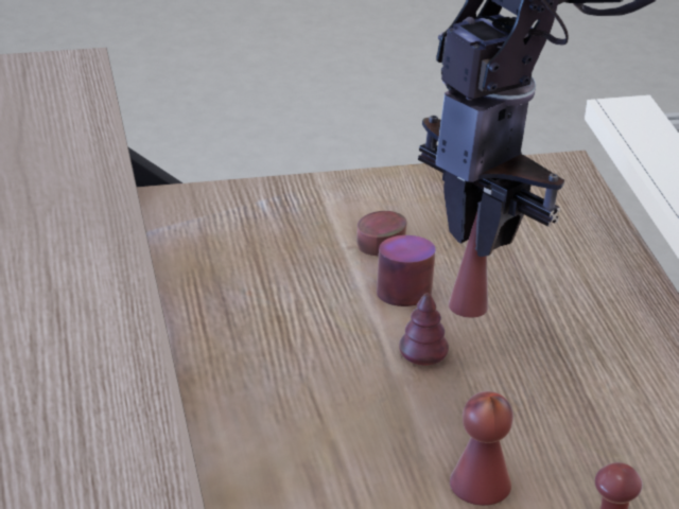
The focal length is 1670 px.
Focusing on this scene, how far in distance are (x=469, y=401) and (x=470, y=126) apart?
0.611 ft

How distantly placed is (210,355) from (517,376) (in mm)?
214

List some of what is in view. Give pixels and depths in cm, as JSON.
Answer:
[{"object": "dark red ridged cone", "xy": [419, 337], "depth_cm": 115.3}, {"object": "slim pointed red cone", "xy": [473, 265], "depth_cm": 101.4}, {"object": "red cone-shaped pawn", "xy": [488, 463], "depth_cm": 103.9}]

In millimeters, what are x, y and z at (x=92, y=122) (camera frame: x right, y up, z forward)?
(-173, 93, 1172)

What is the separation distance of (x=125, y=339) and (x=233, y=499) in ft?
0.465

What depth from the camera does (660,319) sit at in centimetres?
121.8

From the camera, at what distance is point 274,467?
3.517 feet

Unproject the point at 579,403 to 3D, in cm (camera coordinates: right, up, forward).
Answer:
(16.4, -10.1, 113.5)

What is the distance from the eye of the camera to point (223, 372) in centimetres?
114.9

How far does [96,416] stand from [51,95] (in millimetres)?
360

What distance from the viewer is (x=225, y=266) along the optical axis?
125.3cm

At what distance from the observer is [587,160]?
1399 millimetres

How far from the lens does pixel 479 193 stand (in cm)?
100.2

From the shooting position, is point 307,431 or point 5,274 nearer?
point 5,274

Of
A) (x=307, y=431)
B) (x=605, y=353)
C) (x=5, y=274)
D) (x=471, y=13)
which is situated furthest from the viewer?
(x=605, y=353)

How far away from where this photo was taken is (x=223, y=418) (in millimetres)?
1110

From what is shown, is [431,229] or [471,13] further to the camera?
[431,229]

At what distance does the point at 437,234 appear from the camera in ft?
4.261
